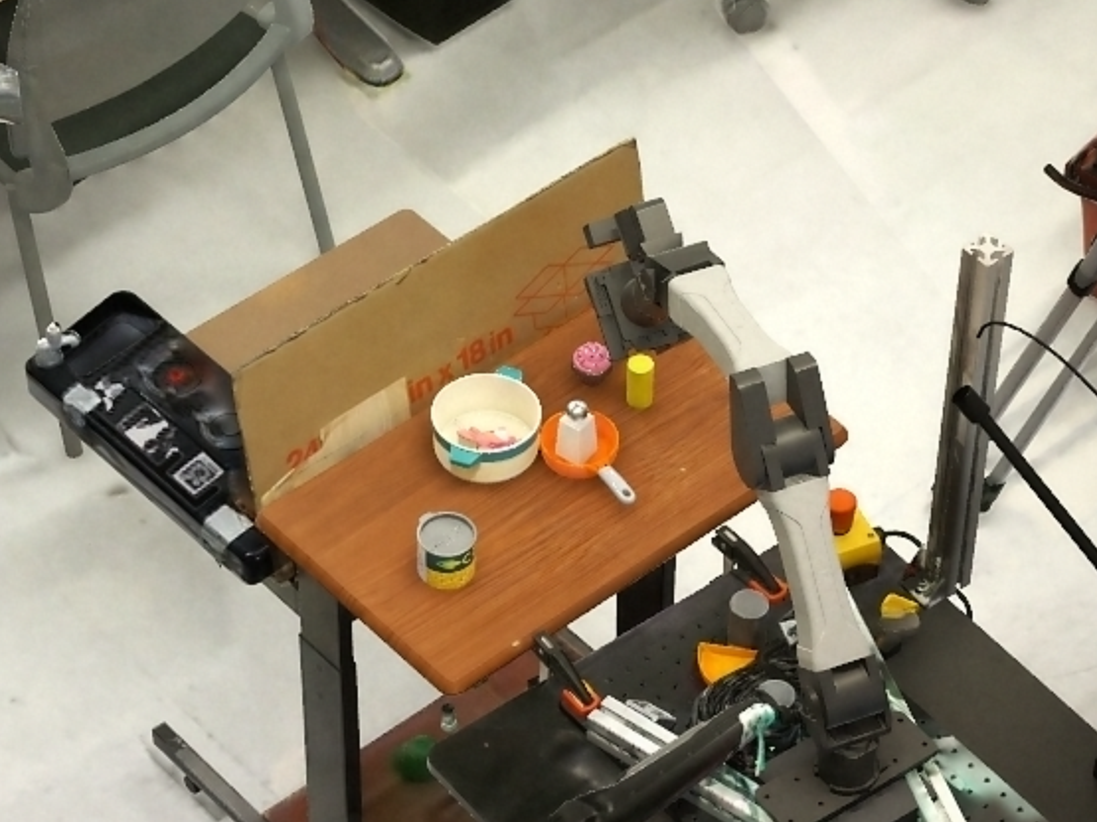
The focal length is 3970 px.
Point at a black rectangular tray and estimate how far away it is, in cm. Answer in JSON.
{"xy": [125, 354], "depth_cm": 476.7}
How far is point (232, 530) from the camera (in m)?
4.554
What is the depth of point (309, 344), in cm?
447.0
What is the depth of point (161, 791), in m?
5.152
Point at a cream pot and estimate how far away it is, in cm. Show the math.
Pixel: (467, 404)
Opposite edges: (434, 442), (541, 412)
Apparent span = √((541 - 434)² + (442 - 412)²) = 111 px
True span ≈ 12.6 cm
Distance = focal length × true span / apparent span = 3970 × 12.6 / 111 = 450.6 cm
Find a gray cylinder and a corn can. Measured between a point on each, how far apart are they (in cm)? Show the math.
Gray cylinder: pixel (746, 617), depth ≈ 431.9 cm
Corn can: pixel (461, 564), depth ≈ 436.4 cm
Offset across the image ≈ 31.4 cm
Depth offset = 436.4 - 431.9 = 4.5 cm
Straight-line distance = √(offset across the image² + depth offset²) = √(31.4² + 4.5²) = 31.7 cm
